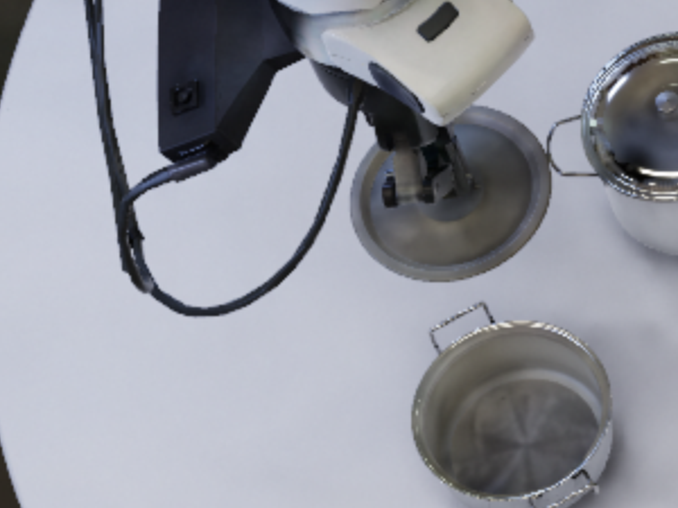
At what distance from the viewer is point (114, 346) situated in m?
2.972

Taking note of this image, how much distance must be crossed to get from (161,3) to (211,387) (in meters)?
0.289

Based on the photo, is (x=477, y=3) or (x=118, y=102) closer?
(x=477, y=3)

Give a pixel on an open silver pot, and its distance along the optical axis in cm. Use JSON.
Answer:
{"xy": [505, 425], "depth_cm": 290.1}

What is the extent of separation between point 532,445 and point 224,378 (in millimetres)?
167

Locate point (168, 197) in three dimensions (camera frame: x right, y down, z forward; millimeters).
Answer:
(-88, -29, 3010)

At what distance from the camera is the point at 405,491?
2.895 m

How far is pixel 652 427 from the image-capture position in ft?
9.462

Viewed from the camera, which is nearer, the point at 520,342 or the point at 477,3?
the point at 477,3

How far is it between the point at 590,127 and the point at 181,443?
0.859ft

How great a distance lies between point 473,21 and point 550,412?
1.043ft

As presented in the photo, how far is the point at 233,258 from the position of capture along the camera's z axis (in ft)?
9.788

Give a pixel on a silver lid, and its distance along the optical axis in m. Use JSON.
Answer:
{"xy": [652, 132], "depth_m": 2.874}

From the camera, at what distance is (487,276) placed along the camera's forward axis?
2947mm

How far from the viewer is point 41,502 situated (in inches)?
115.59

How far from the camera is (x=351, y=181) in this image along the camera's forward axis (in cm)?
299.1

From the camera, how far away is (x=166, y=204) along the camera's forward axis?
3008 millimetres

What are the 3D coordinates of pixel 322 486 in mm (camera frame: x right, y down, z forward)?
(-8, 116, 2907)
